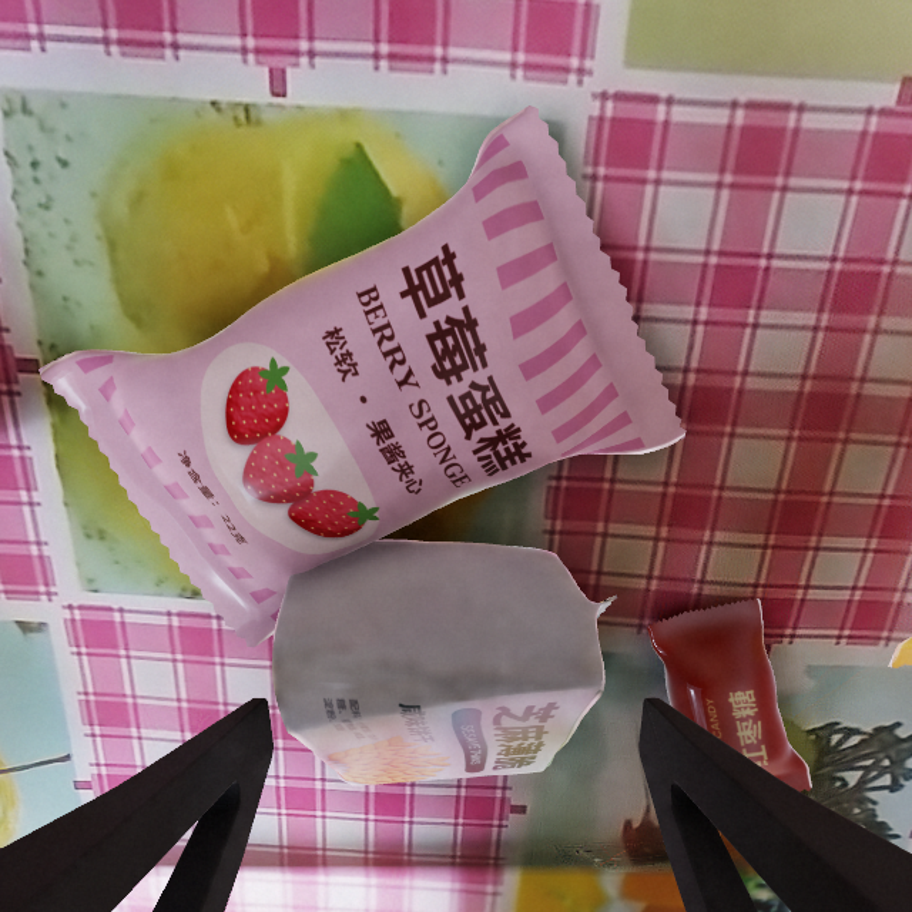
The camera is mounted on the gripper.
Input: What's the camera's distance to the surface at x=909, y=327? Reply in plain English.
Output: It's about 10.8 centimeters away.
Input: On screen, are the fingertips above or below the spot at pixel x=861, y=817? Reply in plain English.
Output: The fingertips appear above the spot at pixel x=861, y=817 in the picture.
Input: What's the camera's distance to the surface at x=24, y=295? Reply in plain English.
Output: It's about 10.7 centimeters away.
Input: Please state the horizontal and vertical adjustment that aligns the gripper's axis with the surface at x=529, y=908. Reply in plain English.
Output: The gripper should go 2.4 centimeters right and 10.2 centimeters down.
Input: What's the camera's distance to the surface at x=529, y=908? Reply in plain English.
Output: It's about 15.5 centimeters away.
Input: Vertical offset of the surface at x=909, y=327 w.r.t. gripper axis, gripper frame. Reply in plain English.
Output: Roughly 8.1 centimeters up.
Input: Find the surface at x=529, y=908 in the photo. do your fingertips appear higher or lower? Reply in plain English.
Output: The fingertips are higher in the photo.
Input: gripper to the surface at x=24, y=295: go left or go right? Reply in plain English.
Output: Pretty sure it's left.
